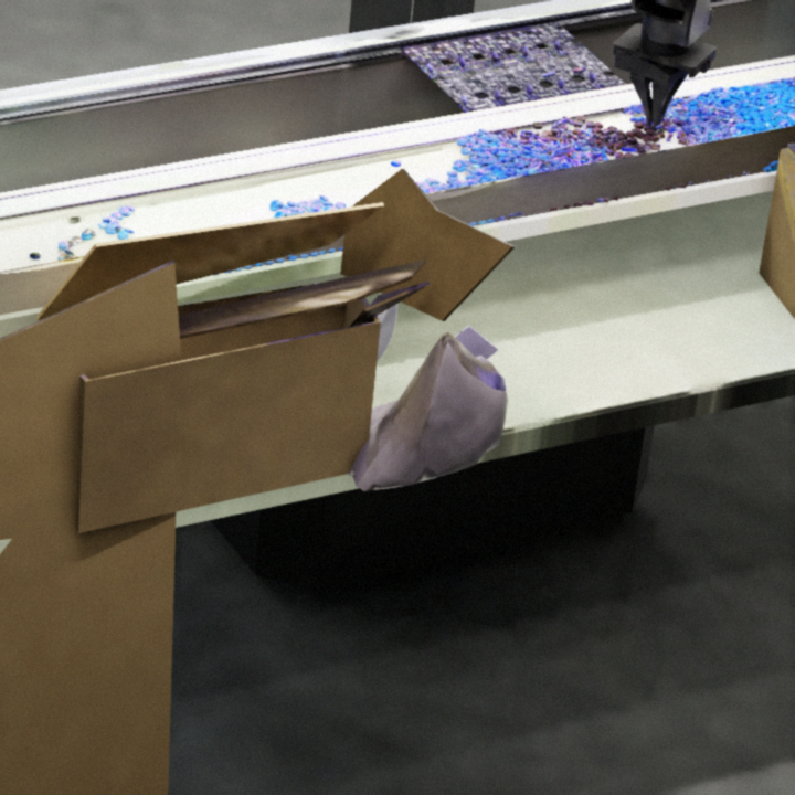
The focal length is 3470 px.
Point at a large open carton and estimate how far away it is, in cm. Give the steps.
Location: (266, 407)
Edges: (255, 220), (318, 480)
Size in the image = √((318 − 255)² + (480 − 220)²) = 268 px
Actual size ≈ 27.7 cm
Distance from the camera = focal length × actual size ÷ size in the image = 3470 × 27.7 ÷ 268 = 358.7 cm
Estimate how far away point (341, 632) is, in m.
4.527
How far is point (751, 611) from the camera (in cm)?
459.9
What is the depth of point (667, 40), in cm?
389.4
